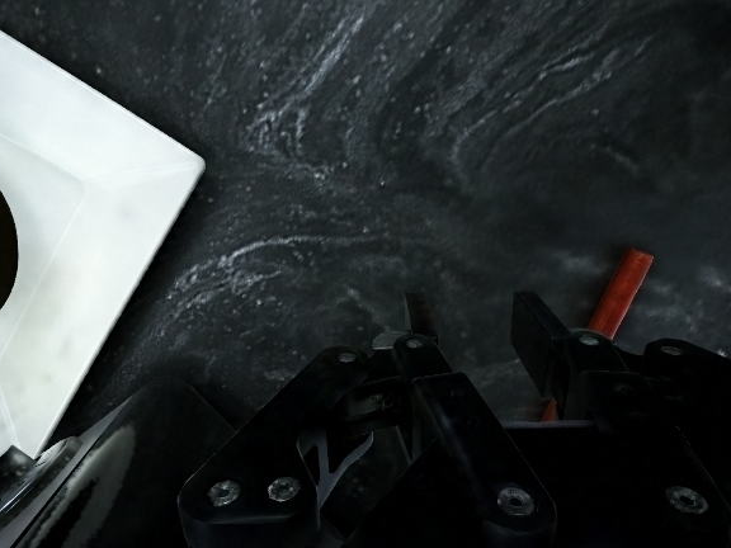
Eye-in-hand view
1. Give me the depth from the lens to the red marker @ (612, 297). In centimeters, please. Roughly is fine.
22 centimeters.
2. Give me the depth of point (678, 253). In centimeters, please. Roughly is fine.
22 centimeters.
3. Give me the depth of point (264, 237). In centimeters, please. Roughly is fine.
21 centimeters.
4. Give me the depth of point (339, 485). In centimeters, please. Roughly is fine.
26 centimeters.
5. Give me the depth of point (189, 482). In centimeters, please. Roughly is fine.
8 centimeters.
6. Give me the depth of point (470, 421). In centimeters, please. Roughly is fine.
9 centimeters.
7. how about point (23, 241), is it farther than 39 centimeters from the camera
No.
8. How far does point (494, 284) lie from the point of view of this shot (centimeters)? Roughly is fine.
22 centimeters.
